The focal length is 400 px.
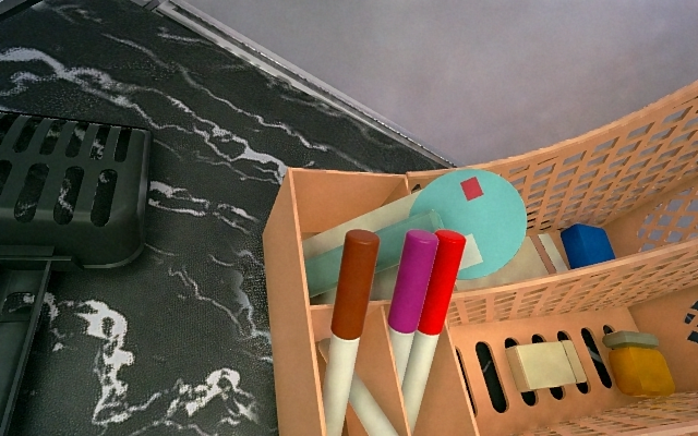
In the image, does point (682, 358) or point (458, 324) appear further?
point (682, 358)

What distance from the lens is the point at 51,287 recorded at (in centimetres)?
21.8

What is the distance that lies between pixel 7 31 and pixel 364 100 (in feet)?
0.95

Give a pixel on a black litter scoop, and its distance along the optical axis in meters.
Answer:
(52, 240), 0.203 meters

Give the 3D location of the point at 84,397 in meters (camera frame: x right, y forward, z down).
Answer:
(-0.133, 0.200, 0.090)

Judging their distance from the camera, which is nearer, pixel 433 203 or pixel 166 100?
pixel 433 203

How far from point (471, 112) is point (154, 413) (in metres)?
0.34

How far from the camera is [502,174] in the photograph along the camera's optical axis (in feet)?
0.84

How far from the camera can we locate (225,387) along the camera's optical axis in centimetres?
22.4

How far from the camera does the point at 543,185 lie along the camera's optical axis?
0.28 metres

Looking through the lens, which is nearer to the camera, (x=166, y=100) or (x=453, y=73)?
(x=166, y=100)

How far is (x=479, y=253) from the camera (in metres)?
0.20

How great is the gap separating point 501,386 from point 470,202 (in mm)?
155

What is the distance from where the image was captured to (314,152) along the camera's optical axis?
330mm

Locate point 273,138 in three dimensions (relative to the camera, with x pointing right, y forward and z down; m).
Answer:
(-0.061, 0.322, -0.064)

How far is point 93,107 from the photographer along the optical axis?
28.0 centimetres

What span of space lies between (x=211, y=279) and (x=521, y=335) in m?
0.23

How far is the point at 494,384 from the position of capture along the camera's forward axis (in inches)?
11.21
